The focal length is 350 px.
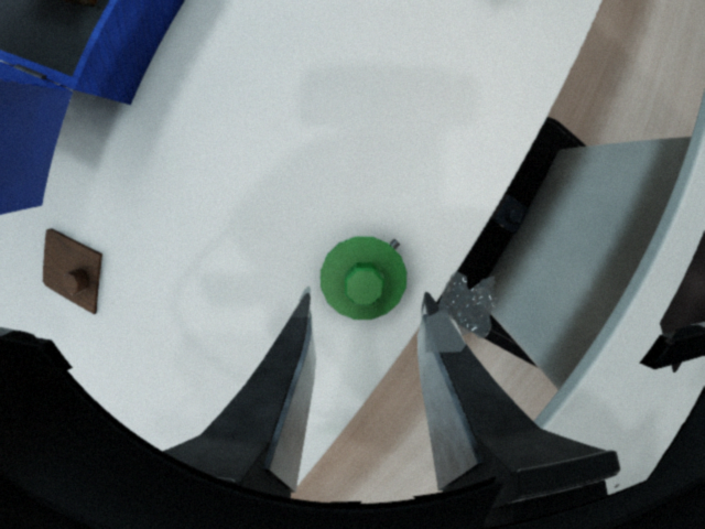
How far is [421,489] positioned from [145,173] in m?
1.39

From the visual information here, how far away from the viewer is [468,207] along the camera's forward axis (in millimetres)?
161

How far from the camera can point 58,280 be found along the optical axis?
167 millimetres

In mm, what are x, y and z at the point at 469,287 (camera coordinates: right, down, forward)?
(264, 51, 765)

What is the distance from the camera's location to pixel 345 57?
0.14 metres

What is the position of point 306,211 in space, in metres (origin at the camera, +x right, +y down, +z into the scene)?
(-0.021, -0.025, 0.161)

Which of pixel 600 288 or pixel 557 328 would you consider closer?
pixel 600 288

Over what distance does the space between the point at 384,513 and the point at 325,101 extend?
0.16 metres

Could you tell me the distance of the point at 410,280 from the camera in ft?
0.56

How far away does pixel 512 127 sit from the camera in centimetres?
15.1

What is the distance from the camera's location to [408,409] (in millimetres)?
1049

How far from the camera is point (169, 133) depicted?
152 millimetres

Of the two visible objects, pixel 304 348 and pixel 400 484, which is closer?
pixel 304 348

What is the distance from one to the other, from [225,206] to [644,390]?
0.32 meters

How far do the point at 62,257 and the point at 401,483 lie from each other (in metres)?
1.32

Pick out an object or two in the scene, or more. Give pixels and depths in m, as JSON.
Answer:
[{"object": "brown rectangular plate", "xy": [73, 260], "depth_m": 0.164}, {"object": "cap", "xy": [359, 276], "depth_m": 0.142}]

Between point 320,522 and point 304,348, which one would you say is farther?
point 304,348

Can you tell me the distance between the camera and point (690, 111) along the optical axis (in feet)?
2.61
